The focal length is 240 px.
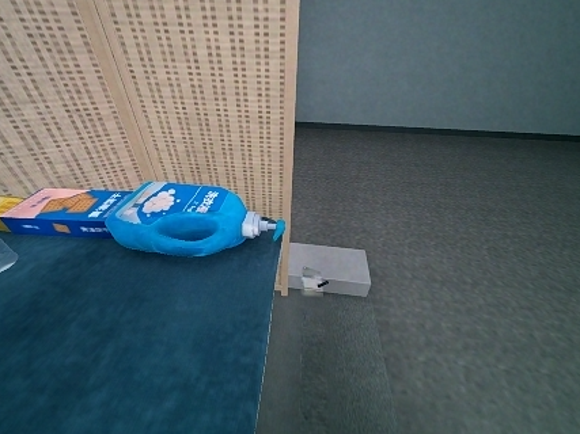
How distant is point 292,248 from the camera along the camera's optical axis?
4.329 ft

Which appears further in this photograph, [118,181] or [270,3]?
[118,181]

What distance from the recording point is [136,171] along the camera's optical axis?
79.5 centimetres

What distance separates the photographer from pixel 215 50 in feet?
1.942

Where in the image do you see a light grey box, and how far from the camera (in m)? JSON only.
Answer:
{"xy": [332, 269], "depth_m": 1.217}

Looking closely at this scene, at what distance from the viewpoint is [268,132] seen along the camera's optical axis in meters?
0.707

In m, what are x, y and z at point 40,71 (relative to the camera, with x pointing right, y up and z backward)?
(-0.602, 0.351, -0.570)

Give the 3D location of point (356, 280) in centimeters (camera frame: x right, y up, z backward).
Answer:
(32.3, -30.9, -116.9)

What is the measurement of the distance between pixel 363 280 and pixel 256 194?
0.694 metres

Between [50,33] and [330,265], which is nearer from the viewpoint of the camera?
[50,33]

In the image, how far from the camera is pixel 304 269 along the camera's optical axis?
3.972 ft

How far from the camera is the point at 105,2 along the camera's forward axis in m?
0.549

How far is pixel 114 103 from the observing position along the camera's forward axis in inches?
26.42

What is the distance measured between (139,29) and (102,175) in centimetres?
43.5

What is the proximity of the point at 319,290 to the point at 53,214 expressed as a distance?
1.064 meters

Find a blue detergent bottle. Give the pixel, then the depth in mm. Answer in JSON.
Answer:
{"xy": [204, 232], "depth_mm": 389}

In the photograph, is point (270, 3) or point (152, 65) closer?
point (270, 3)

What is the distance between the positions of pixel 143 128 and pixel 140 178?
17.6cm

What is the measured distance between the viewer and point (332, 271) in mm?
1203
